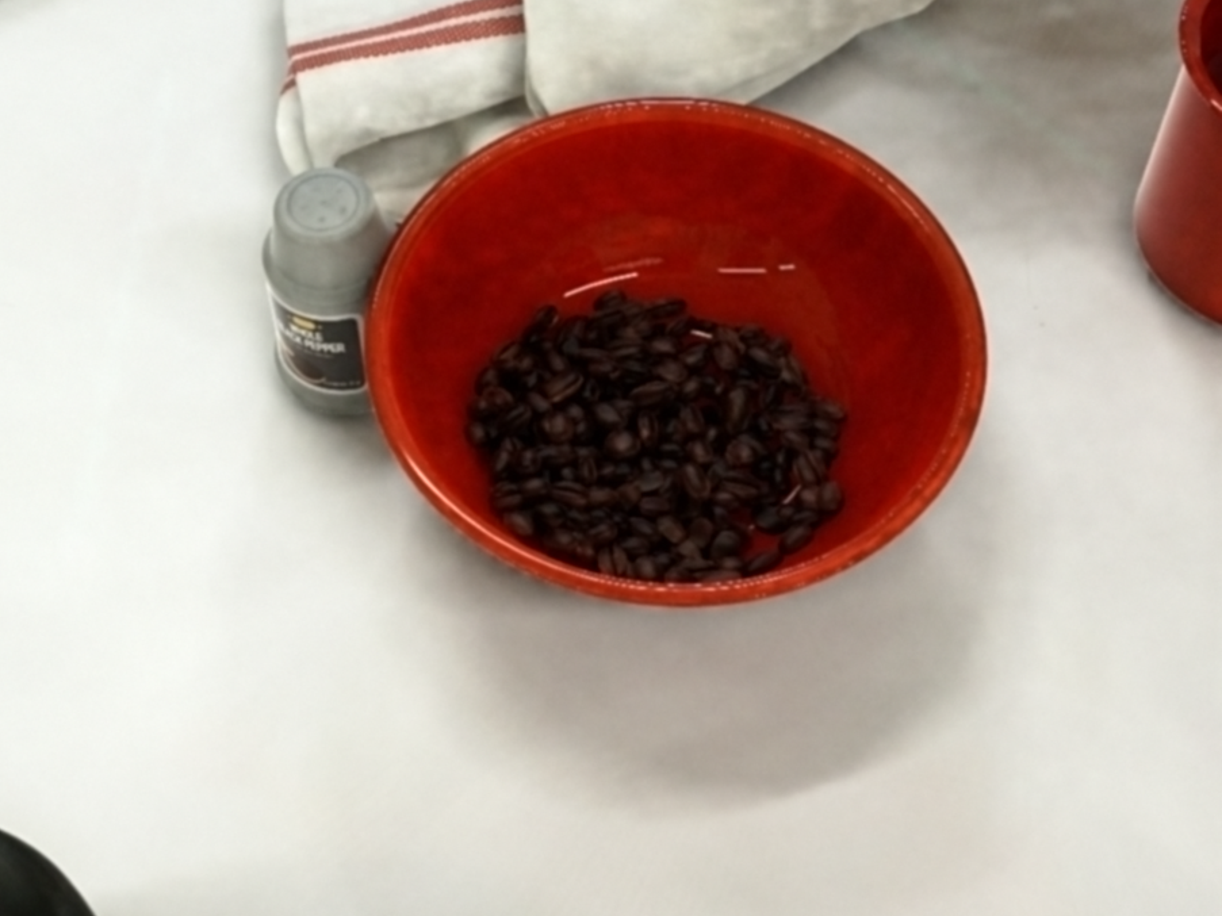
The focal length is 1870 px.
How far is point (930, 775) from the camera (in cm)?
48.1
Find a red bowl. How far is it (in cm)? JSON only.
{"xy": [663, 195], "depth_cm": 55.2}
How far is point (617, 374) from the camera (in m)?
0.528
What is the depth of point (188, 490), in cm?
53.3
